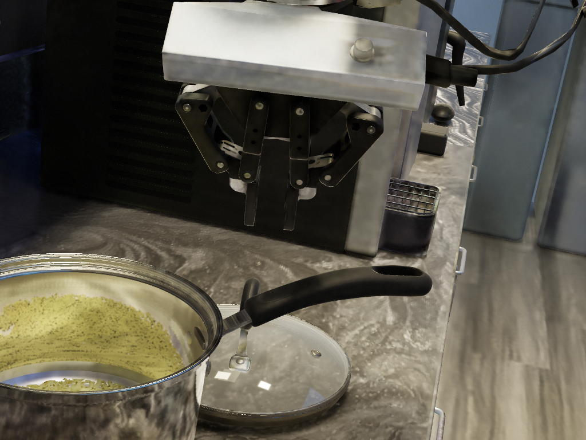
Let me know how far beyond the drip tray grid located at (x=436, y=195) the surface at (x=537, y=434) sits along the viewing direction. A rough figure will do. 1.28 m
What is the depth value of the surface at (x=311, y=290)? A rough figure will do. 0.57 m
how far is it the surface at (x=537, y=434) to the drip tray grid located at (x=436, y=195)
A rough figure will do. 1.48 m
